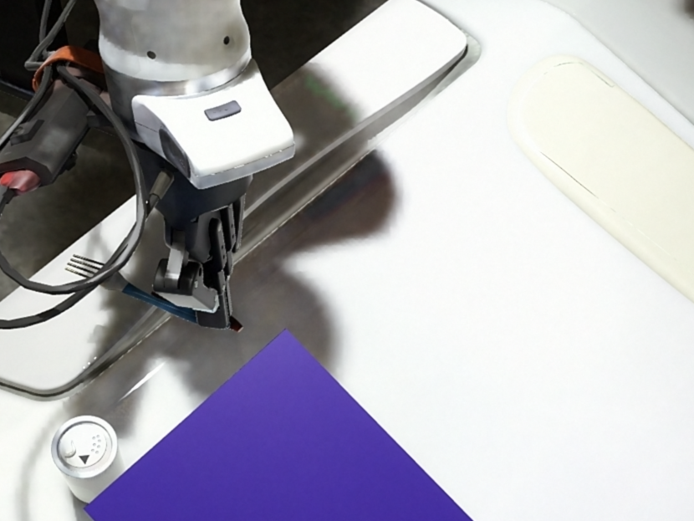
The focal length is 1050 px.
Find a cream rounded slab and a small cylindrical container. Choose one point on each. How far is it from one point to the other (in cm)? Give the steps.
Cream rounded slab: pixel (592, 169), depth ≈ 94.6 cm
Small cylindrical container: pixel (94, 449), depth ≈ 69.7 cm
Offset across the image ≈ 42.7 cm
Depth offset = 94.6 - 69.7 = 24.9 cm
Straight-line distance = sqrt(offset across the image^2 + depth offset^2) = sqrt(42.7^2 + 24.9^2) = 49.4 cm
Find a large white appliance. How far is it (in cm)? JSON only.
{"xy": [318, 114], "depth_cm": 97.1}
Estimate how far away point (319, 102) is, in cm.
98.3
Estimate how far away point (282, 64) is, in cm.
199.4
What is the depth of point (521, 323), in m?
0.885
